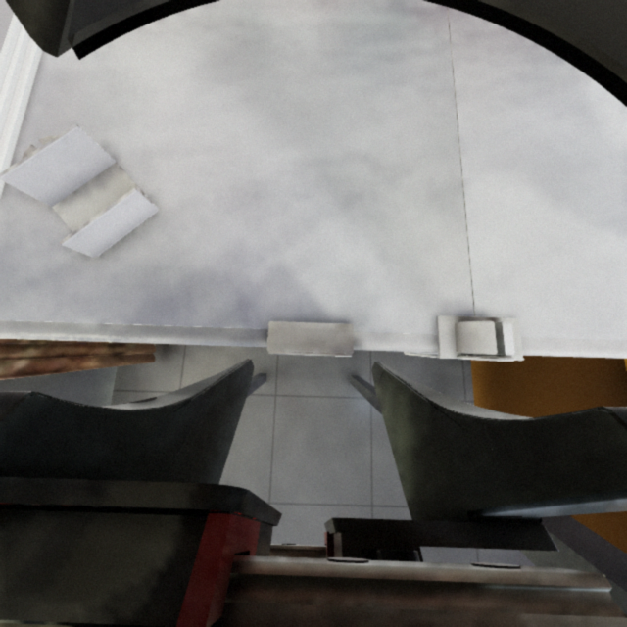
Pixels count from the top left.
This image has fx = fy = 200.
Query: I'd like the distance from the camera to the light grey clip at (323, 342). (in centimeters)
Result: 14.4
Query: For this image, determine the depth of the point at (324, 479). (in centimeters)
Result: 129.8
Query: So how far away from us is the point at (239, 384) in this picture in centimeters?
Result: 12.3
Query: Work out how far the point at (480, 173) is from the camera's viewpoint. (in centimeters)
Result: 17.3
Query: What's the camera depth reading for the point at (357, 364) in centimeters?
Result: 140.8
